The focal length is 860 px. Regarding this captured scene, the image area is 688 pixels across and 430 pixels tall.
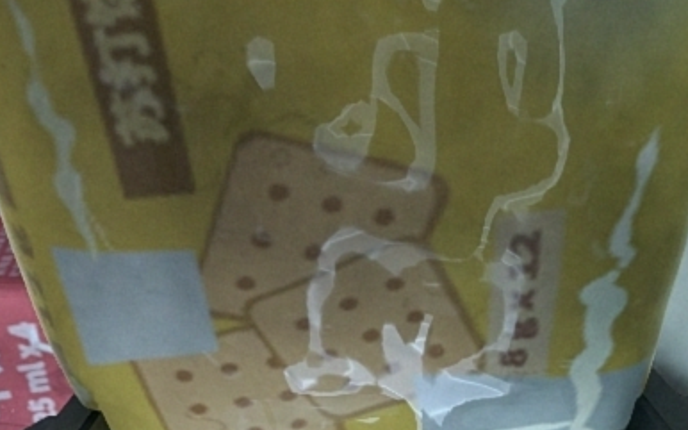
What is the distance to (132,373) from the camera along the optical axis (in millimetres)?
120

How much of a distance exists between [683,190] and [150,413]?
0.079 metres

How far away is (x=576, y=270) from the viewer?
105 millimetres

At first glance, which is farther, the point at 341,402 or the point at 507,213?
the point at 341,402

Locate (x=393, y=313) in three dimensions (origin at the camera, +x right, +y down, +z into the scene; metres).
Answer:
(0.006, 0.013, 0.112)

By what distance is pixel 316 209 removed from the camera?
0.330 feet

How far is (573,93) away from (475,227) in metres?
0.020

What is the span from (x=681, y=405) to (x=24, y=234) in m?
0.094

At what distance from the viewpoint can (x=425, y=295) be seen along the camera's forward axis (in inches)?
4.33

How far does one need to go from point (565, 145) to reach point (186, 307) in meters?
0.052

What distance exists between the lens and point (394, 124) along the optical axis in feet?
0.311

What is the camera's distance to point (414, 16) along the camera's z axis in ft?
0.288

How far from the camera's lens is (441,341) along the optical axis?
11.5 cm

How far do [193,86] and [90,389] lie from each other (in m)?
0.056

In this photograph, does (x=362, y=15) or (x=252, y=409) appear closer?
(x=362, y=15)

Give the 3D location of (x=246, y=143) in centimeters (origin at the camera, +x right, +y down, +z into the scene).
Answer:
(-1.1, -0.8, 9.6)

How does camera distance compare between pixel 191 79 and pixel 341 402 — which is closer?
pixel 191 79

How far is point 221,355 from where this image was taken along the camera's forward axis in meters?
0.116

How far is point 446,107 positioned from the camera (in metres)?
0.094

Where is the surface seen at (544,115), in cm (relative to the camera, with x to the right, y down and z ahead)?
(2.2, -1.1, 9.3)

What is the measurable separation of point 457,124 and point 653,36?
0.073ft
